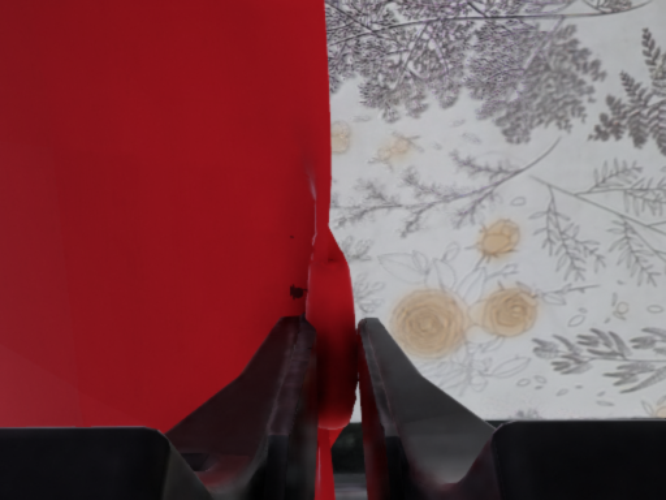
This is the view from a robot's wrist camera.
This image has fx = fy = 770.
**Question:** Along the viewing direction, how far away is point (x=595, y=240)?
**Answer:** 378 millimetres

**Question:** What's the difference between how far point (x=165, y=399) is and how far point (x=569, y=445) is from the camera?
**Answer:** 155 millimetres

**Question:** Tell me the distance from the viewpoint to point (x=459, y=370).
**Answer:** 400 millimetres

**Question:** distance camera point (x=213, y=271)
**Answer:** 172 millimetres

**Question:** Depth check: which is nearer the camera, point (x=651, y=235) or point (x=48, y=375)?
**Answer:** point (x=48, y=375)

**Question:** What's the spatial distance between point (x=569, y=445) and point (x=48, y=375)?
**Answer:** 224 millimetres

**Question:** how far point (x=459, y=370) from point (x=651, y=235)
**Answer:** 117 millimetres

